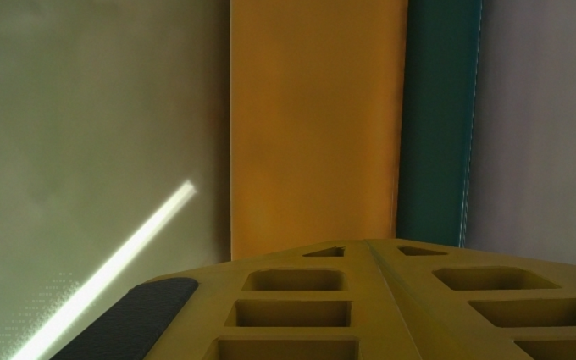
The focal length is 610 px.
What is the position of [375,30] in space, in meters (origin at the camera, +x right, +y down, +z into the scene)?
(0.018, -0.031, 0.129)

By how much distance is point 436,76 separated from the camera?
0.398 ft

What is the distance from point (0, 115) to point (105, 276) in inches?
1.94

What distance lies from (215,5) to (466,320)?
5.61 inches

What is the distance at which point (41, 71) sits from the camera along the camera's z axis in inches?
5.46

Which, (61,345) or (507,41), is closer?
(507,41)

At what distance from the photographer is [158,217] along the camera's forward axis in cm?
17.0

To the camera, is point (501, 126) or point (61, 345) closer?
point (501, 126)

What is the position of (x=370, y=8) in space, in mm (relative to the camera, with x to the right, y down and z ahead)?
(17, -36, 129)

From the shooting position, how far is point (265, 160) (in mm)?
166

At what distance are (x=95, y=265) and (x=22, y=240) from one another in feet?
0.069

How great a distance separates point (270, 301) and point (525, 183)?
8.6cm

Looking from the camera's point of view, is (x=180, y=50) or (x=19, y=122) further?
(x=180, y=50)

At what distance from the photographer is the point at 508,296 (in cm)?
5.7

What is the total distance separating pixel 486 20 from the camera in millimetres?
128

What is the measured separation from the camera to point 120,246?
0.530 feet

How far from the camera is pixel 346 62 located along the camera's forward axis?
0.138m
